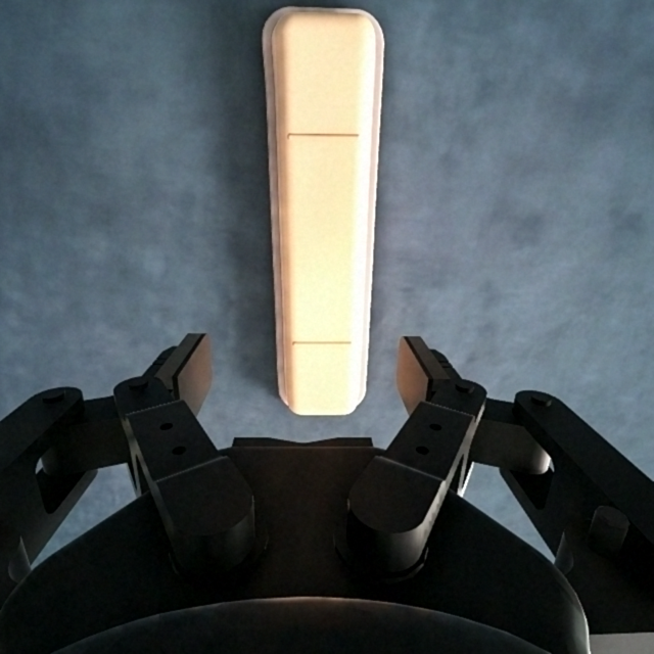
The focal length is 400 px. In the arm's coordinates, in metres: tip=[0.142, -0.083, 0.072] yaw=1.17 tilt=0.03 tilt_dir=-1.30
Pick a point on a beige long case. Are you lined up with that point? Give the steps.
Beige long case: pixel (326, 270)
Going straight down, the gripper lands at: (308, 310)
Gap right in the image ≈ 0.008 m
Gap up in the image ≈ 0.021 m
Image right, in the arm's axes = (cos(yaw), sin(yaw)) = (cos(1.17), sin(1.17)) = (0.390, 0.921)
Image up, in the arm's axes = (-sin(yaw), cos(yaw)) = (-0.921, 0.390)
Move = gap right × image right + gap up × image up = 0.008 × (0.390, 0.921) + 0.021 × (-0.921, 0.390) = (-0.016, 0.016) m
Goal = tip + move = (0.142, -0.083) + (-0.016, 0.016) = (0.126, -0.067) m
Length of the move = √((-0.016)² + 0.016²) = 0.023 m
Lined up (within 0.02 m)? 0.023 ≥ 0.02, so no
